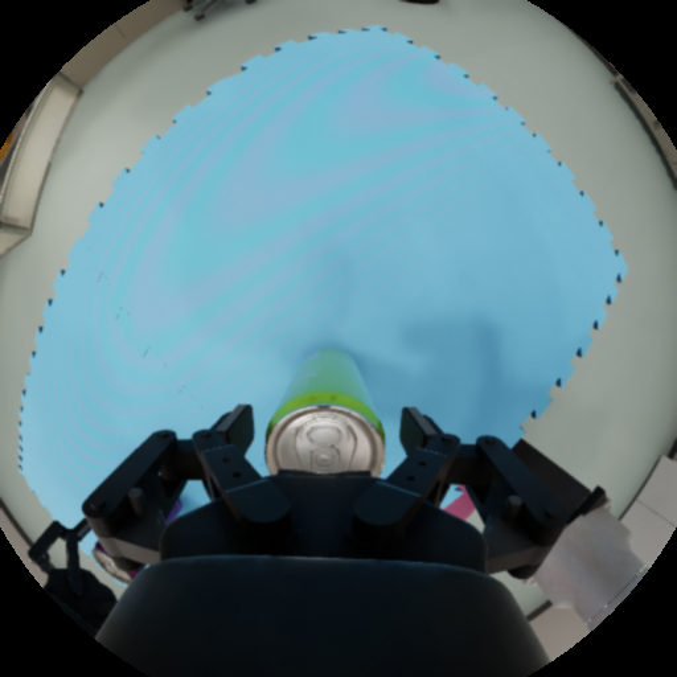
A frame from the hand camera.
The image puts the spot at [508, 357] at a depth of 25.6 cm.
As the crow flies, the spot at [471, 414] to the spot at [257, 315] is 24.9 cm.
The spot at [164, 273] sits 23.5 cm from the camera.
